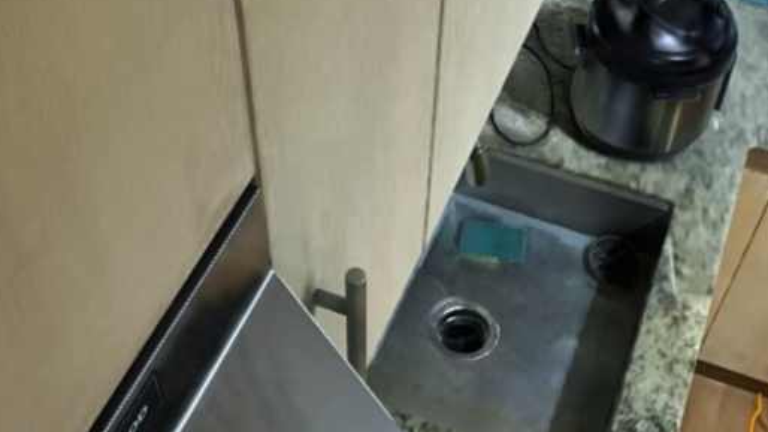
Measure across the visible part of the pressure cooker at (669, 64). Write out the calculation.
Real span ≈ 24.7 cm
Opposite edges: (576, 68), (735, 62)
Span in pixels = √((735 − 576)² + (68 − 62)²) = 159 px
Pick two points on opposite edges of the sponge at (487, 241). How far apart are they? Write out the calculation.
Real span ≈ 11.1 cm
Opposite edges: (460, 237), (524, 248)
Span in pixels = √((524 − 460)² + (248 − 237)²) = 65 px
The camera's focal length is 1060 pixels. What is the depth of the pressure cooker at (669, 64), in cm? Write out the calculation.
Distance from the camera = focal length × real span ÷ span in pixels = 1060 × 24.7 ÷ 159 = 164.7 cm
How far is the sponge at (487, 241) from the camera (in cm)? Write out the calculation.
Distance from the camera = focal length × real span ÷ span in pixels = 1060 × 11.1 ÷ 65 = 181.0 cm
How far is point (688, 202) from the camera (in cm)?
173.7
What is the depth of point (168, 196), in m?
0.398
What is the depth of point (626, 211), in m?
1.780
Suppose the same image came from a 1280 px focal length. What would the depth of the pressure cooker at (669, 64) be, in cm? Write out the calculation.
Distance from the camera = focal length × real span ÷ span in pixels = 1280 × 24.7 ÷ 159 = 198.8 cm
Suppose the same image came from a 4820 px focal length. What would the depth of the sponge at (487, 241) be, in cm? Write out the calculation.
Distance from the camera = focal length × real span ÷ span in pixels = 4820 × 11.1 ÷ 65 = 823.1 cm
